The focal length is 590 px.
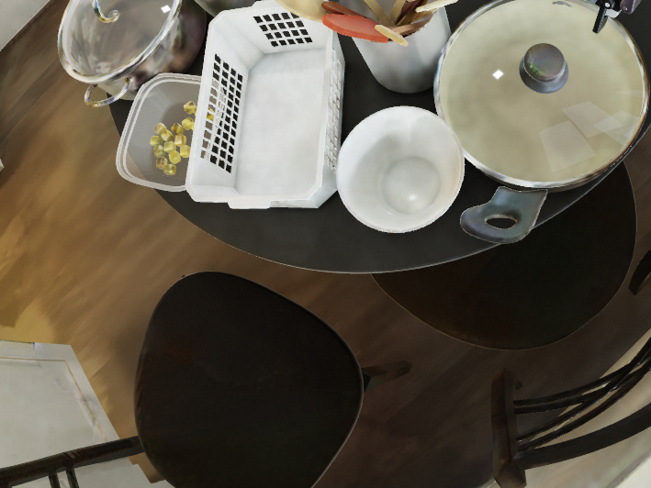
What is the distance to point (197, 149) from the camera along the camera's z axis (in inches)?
30.47

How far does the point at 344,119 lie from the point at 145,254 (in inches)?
45.74

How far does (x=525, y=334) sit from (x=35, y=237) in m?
1.725

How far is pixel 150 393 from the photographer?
117.8 cm

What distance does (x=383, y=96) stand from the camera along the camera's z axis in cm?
81.7

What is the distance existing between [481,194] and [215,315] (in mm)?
621

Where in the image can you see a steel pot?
(176,52)

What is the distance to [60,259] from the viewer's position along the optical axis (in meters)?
1.921

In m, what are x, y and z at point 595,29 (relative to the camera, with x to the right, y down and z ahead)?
(0.275, -0.217, 0.532)

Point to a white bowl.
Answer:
(390,155)

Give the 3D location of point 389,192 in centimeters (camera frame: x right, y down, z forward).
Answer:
(8.5, -6.8, 77.7)

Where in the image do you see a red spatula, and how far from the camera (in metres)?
(347, 27), 0.617 metres

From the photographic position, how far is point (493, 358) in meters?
1.428

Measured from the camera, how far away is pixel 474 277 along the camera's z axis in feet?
3.331

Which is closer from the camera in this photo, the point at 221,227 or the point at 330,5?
the point at 330,5

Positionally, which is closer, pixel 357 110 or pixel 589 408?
pixel 357 110

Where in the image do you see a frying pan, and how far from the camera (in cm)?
(504,197), 66.7 cm

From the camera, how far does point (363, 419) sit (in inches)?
59.34

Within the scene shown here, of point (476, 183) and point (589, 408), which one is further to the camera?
point (589, 408)

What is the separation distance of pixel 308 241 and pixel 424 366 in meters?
0.787

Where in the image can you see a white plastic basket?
[268,135]

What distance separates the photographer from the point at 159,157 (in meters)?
0.908
